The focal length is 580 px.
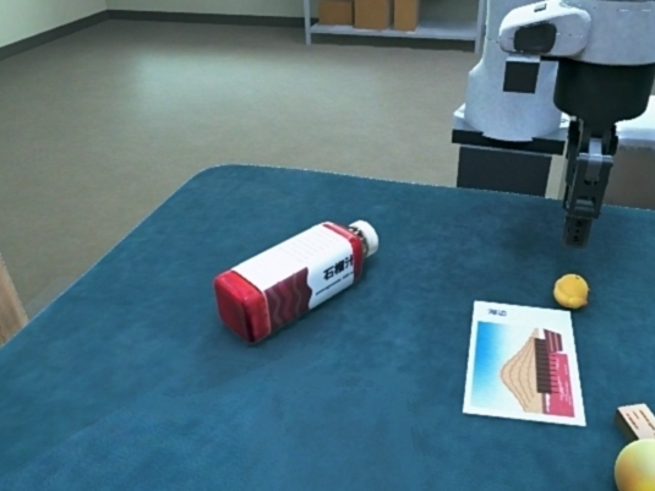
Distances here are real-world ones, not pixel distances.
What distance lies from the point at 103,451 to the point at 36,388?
0.344 ft

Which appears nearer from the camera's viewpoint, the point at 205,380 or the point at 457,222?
the point at 205,380

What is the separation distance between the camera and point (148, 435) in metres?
0.473

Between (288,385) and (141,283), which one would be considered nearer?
(288,385)

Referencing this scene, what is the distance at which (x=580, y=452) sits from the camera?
1.441 feet

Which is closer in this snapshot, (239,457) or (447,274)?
(239,457)

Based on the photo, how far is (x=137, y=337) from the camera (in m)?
0.570

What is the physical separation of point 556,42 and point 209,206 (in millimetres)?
487

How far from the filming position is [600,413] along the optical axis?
18.43 inches

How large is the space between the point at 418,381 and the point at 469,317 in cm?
10.1

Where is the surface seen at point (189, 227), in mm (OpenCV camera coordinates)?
(-174, -23, 734)

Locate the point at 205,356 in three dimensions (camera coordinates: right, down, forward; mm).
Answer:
(-113, 103, 543)

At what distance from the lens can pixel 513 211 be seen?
73.4 cm

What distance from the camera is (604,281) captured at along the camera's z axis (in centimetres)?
60.9

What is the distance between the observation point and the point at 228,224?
73.5 cm

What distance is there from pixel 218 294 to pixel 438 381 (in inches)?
8.62

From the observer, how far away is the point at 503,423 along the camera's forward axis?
0.465 m
